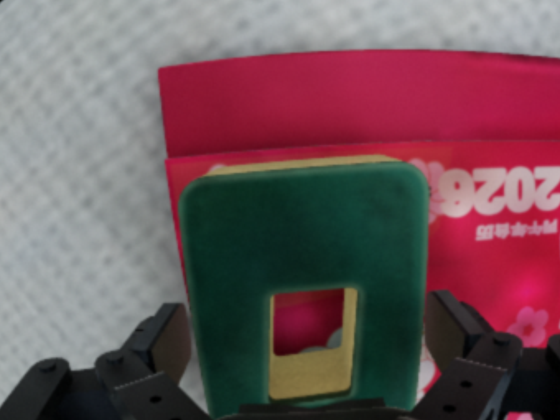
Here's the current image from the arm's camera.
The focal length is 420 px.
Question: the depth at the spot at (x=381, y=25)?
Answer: 5.6 inches

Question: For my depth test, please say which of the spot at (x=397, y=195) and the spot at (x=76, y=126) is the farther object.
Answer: the spot at (x=76, y=126)

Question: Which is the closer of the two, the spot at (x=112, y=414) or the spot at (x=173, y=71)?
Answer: the spot at (x=112, y=414)

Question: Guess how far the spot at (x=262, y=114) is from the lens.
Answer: 5.6 inches

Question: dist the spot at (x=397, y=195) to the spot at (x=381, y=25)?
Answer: 2.9 inches

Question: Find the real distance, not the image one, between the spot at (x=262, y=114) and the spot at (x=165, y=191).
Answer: 1.9 inches

